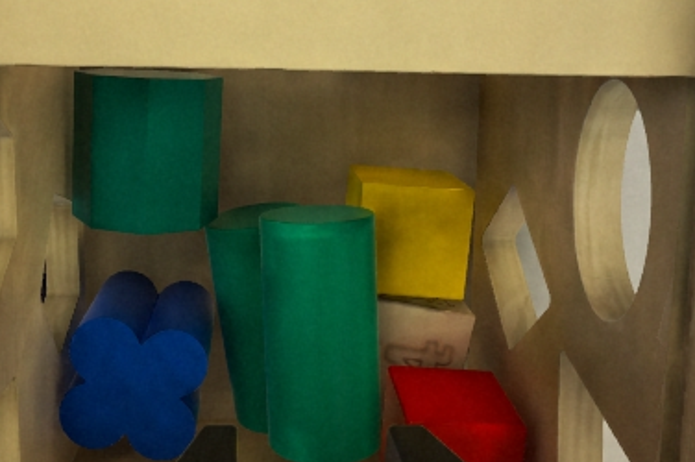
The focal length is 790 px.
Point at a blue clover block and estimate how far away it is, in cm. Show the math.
Pixel: (126, 363)
Edge pixels: (70, 352), (204, 375)
Span in the image = sqrt((204 - 70)^2 + (375 - 352)^2) = 136 px
True span: about 3.5 cm
Distance from the camera = focal length * true span / span in the image = 790 * 3.5 / 136 = 20.3 cm
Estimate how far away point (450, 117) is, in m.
0.237
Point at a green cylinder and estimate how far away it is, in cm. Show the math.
Pixel: (322, 422)
Edge pixels: (264, 337), (378, 333)
Span in the image = sqrt((378 - 264)^2 + (337 - 333)^2) = 114 px
True span: about 2.8 cm
Distance from the camera = focal length * true span / span in the image = 790 * 2.8 / 114 = 19.4 cm
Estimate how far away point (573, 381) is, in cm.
17.6
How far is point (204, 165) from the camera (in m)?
0.209
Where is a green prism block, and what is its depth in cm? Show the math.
Pixel: (154, 185)
Edge pixels: (142, 234), (149, 70)
Span in the image = sqrt((149 - 142)^2 + (234 - 70)^2) = 164 px
True span: about 4.4 cm
Distance from the camera = focal length * true span / span in the image = 790 * 4.4 / 164 = 21.2 cm
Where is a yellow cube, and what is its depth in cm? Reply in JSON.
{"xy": [422, 257], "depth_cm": 21.3}
